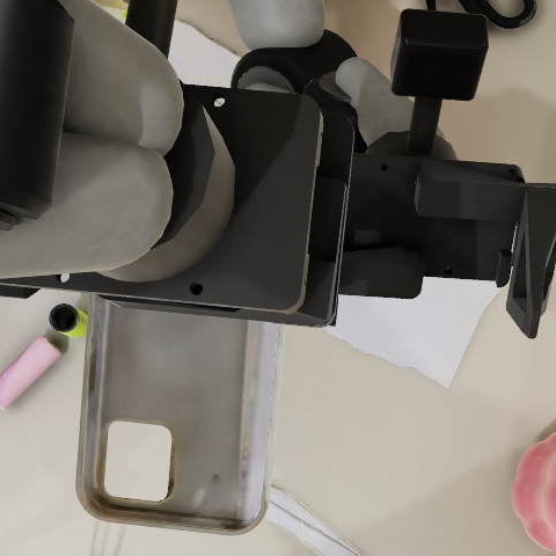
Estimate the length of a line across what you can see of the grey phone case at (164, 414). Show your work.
Actual span ≈ 7.4 cm
Edge pixels: (81, 407), (276, 425)
Apparent span = √((276 − 81)² + (425 − 407)²) = 196 px
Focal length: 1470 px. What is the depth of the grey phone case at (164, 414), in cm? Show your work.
Distance from the camera = focal length × actual span ÷ apparent span = 1470 × 7.4 ÷ 196 = 55.5 cm
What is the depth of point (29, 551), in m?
0.91
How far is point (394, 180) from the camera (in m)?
0.73
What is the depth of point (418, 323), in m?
0.93
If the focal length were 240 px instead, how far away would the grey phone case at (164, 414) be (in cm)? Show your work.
Distance from the camera = focal length × actual span ÷ apparent span = 240 × 7.4 ÷ 196 = 9.1 cm
